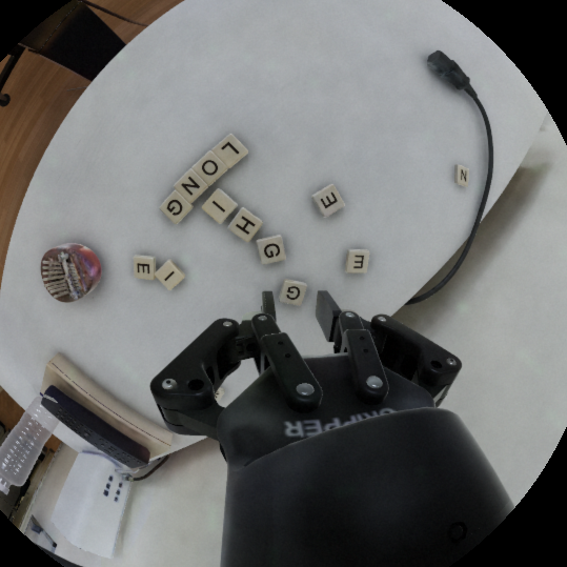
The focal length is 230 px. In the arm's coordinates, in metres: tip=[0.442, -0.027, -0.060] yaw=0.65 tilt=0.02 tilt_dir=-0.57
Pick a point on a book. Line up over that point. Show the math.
Book: at (87, 388)
Where the gripper would land: (290, 293)
Gap right in the image ≈ -0.236 m
Gap up in the image ≈ -0.122 m
Image right, in the arm's axes = (cos(yaw), sin(yaw)) = (cos(0.65), sin(0.65)) = (0.796, 0.605)
Image up, in the arm's axes = (-sin(yaw), cos(yaw)) = (-0.605, 0.796)
Move = gap right * image right + gap up * image up = -0.236 * (0.796, 0.605) + (-0.122) * (-0.605, 0.796) = (-0.114, -0.240) m
Target = tip + move = (0.442, -0.027) + (-0.114, -0.240) = (0.328, -0.267) m
Distance to move = sqrt((-0.114)^2 + (-0.240)^2) = 0.266 m
Lined up already (within 0.02 m)? 0.266 >= 0.02, so no
